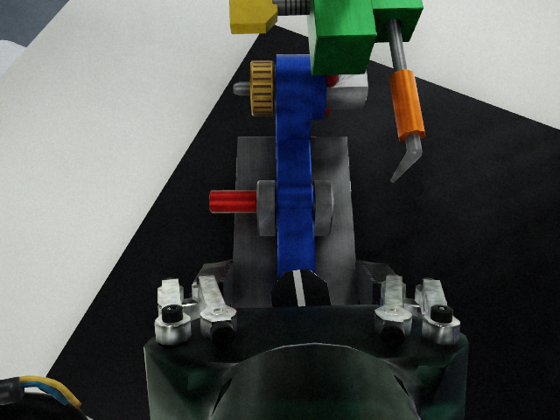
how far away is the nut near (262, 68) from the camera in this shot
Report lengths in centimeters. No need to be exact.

around 21 cm

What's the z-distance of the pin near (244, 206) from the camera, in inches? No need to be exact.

around 8 in

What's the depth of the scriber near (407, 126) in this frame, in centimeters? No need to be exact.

around 14 cm

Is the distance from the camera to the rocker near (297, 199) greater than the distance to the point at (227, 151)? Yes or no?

no

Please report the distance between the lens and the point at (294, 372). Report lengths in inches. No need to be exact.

around 3 in

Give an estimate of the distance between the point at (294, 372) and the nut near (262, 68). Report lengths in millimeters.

around 162 mm

